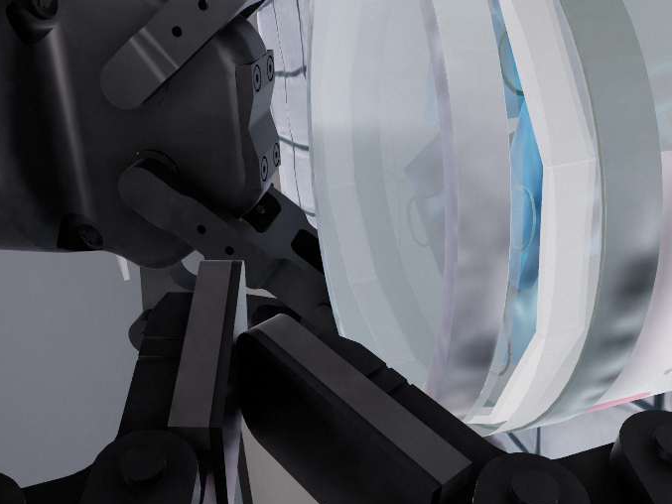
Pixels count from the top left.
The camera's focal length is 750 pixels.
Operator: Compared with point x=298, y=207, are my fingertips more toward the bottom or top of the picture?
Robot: The fingertips are nearer the bottom of the picture than point x=298, y=207.
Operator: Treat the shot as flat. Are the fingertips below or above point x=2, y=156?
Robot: The fingertips appear below point x=2, y=156 in the shot.
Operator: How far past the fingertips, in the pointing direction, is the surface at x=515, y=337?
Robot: 2.0 cm from the fingertips.
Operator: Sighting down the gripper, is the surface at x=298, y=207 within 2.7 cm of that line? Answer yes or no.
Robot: no
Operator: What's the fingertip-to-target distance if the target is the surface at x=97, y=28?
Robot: Something like 10.1 cm.
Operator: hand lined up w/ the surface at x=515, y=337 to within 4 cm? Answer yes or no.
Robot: no
